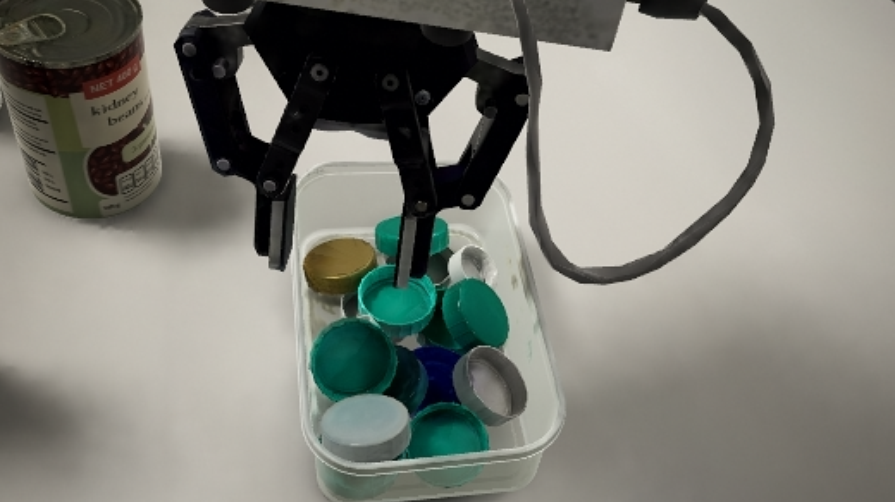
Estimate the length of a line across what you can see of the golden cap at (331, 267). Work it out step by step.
Real span ≈ 3.9 cm
Endpoints: (304, 273), (376, 259)
Span in pixels = √((376 - 304)² + (273 - 259)²) = 73 px
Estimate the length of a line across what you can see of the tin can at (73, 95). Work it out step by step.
Real span ≈ 7.1 cm
Endpoints: (10, 114), (147, 73)
Span in pixels = √((147 - 10)² + (114 - 73)²) = 143 px
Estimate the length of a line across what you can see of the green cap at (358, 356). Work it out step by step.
Real span ≈ 4.0 cm
Endpoints: (310, 364), (395, 351)
Span in pixels = √((395 - 310)² + (364 - 351)²) = 86 px
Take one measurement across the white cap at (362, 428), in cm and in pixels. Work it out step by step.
Real span ≈ 4.0 cm
Endpoints: (320, 428), (411, 428)
Span in pixels = 411 - 320 = 91 px
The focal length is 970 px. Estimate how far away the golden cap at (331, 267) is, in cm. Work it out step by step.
Depth = focal length · real span / span in pixels = 970 · 3.9 / 73 = 51.8 cm
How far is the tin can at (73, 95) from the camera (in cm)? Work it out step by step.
Depth = focal length · real span / span in pixels = 970 · 7.1 / 143 = 48.2 cm
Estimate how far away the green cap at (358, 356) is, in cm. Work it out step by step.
Depth = focal length · real span / span in pixels = 970 · 4.0 / 86 = 45.1 cm
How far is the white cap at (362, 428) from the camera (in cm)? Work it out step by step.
Depth = focal length · real span / span in pixels = 970 · 4.0 / 91 = 42.6 cm
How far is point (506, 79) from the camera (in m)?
0.362
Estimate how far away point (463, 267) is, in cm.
53.6
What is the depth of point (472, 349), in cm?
47.9
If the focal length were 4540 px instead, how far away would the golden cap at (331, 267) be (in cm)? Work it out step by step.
Depth = focal length · real span / span in pixels = 4540 · 3.9 / 73 = 242.5 cm
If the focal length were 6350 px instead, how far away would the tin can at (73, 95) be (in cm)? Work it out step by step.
Depth = focal length · real span / span in pixels = 6350 · 7.1 / 143 = 315.3 cm
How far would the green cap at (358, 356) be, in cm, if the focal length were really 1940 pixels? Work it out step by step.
Depth = focal length · real span / span in pixels = 1940 · 4.0 / 86 = 90.2 cm
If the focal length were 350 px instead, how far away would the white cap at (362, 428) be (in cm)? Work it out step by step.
Depth = focal length · real span / span in pixels = 350 · 4.0 / 91 = 15.4 cm
